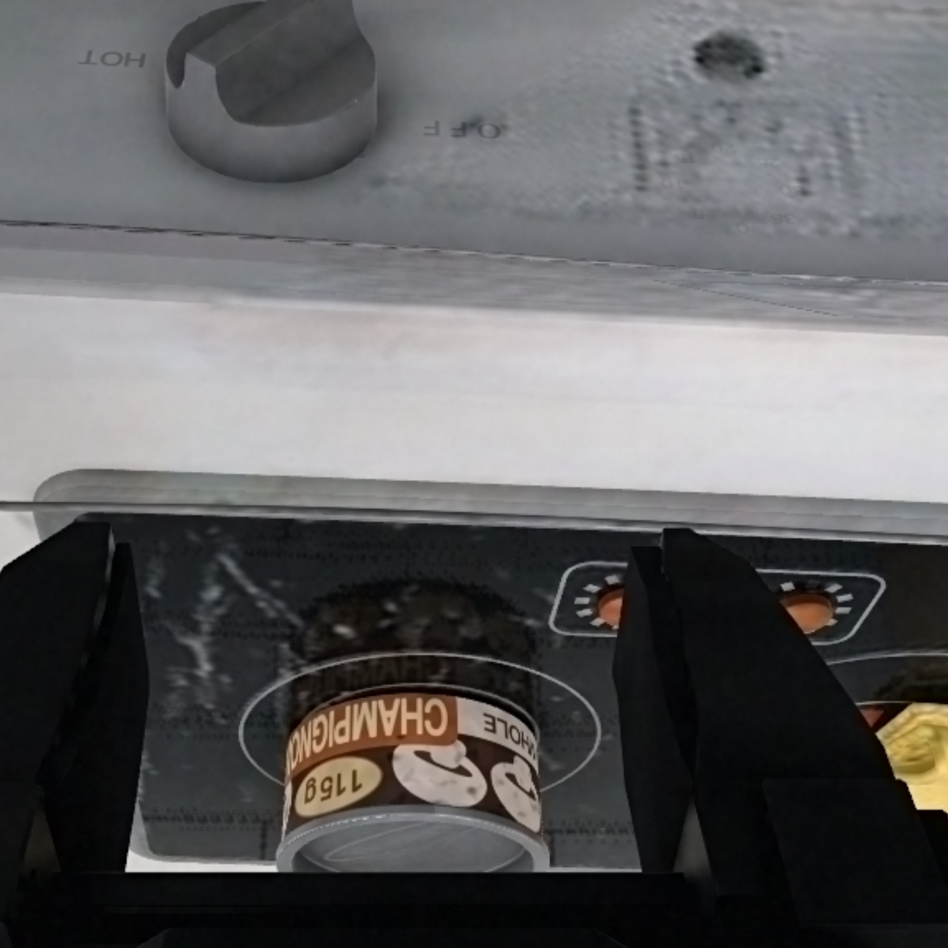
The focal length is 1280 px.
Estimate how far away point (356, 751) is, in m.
0.296
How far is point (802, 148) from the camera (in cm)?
25.4
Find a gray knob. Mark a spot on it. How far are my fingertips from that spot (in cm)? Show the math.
Where the fingertips would meet: at (384, 587), depth ≈ 14.2 cm
Gray knob: at (292, 89), depth ≈ 23.4 cm
Ahead = object depth − fingertip depth = 23.4 − 14.2 = 9.2 cm
Right of the fingertips ≈ -1.7 cm
Down from the fingertips ≈ -8.3 cm
Straight-line distance = √(ahead² + right² + down²) = √(9.2² + (-1.7)² + (-8.3)²) = 12.5 cm
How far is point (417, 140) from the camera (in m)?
0.247
